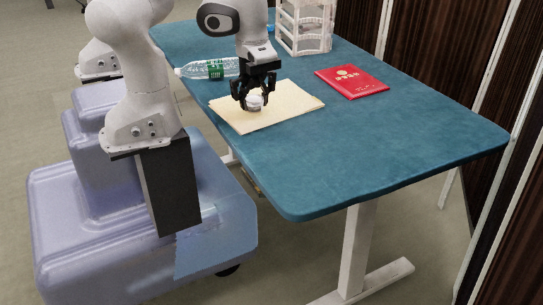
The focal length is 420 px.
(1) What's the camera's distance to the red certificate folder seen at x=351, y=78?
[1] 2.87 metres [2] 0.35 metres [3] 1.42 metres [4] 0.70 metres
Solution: 3
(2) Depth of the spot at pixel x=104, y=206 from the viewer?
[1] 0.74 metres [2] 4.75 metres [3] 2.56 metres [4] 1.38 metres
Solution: 4
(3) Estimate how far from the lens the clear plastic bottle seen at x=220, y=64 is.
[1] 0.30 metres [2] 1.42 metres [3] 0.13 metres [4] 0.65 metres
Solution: 2
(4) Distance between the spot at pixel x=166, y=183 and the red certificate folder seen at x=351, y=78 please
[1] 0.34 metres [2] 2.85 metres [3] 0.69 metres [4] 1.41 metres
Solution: 3
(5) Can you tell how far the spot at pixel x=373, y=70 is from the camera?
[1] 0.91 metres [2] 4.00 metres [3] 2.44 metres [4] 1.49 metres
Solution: 4
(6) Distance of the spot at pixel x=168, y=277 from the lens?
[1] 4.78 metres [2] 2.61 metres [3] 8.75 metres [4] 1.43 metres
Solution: 4
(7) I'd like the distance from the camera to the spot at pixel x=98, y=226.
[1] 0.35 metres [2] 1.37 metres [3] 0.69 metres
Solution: 2
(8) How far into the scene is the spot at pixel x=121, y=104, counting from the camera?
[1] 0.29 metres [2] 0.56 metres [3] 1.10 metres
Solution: 3
